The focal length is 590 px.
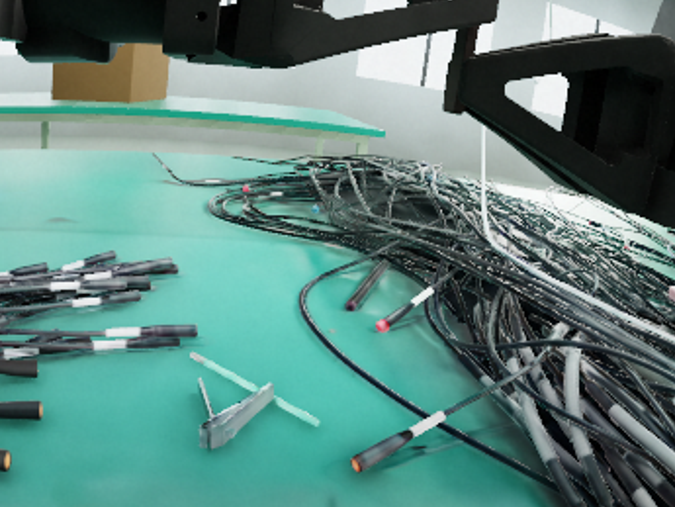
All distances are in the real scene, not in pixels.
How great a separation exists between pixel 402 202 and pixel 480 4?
20.28 inches

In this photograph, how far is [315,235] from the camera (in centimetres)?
61.9

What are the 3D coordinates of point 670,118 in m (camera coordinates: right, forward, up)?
(0.121, 0.187, 0.052)

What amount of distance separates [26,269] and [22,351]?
14.4cm

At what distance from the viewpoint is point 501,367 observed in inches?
12.41

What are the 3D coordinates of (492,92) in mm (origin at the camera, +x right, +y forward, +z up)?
(52, 190, 55)

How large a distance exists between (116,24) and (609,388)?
283 mm

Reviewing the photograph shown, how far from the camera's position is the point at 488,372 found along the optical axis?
1.189 feet

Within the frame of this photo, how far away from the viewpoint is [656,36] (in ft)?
0.59

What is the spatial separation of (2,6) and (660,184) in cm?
21.8

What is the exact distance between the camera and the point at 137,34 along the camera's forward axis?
16.7 centimetres

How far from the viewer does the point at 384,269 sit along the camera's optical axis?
0.54 metres

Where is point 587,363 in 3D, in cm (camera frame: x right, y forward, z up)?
(14.5, 31.3, -5.9)

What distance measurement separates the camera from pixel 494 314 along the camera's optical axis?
1.231 ft

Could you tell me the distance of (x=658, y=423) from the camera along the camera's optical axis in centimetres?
24.7

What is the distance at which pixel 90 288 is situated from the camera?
1.244 feet
